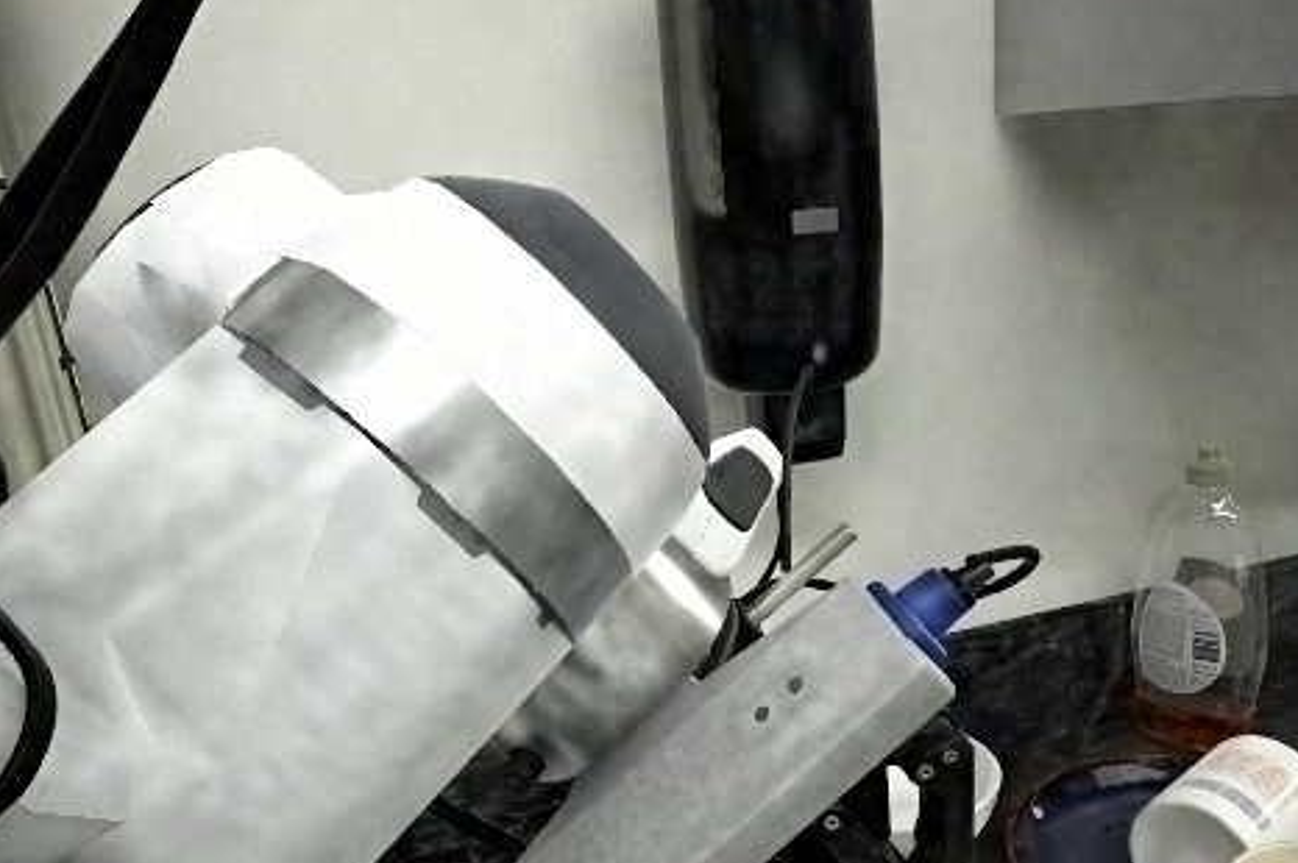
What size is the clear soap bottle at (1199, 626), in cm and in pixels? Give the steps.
Real size ≈ 19.8 cm
Opposite edges: (1199, 487), (1199, 750)
Size in the image = 750 - 487 = 263 px
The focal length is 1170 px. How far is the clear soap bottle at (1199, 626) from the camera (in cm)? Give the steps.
Distance from the camera = focal length · real size / size in the image = 1170 · 19.8 / 263 = 88.1 cm
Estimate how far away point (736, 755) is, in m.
0.285
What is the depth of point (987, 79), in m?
0.750
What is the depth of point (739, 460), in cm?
37.7
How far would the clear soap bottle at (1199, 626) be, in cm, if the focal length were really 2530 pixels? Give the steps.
Distance from the camera = focal length · real size / size in the image = 2530 · 19.8 / 263 = 190.5 cm
